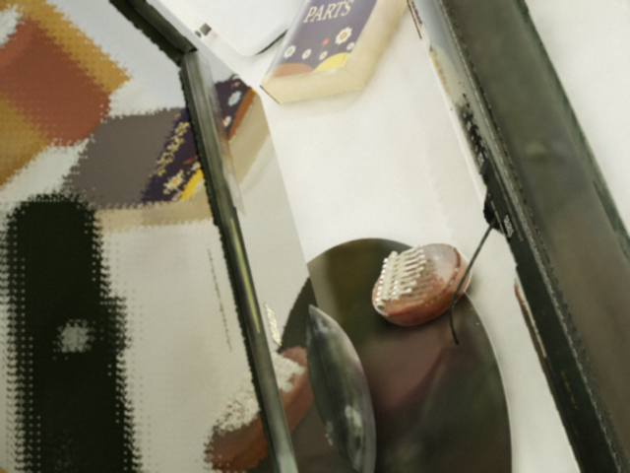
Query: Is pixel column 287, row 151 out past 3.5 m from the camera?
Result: No
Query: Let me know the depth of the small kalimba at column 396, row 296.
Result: 1.49 m
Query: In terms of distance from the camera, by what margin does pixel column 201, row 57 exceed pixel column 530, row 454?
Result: 0.33 m
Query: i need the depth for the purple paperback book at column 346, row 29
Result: 1.75 m
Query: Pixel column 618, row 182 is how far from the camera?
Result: 1.45 m
